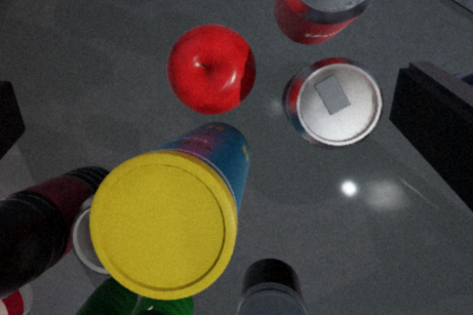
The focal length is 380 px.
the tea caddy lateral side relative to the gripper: left
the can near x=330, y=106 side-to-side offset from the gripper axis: 7.7 centimetres to the right
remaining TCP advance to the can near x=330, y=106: 14.0 centimetres
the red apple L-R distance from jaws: 0.6 centimetres to the right
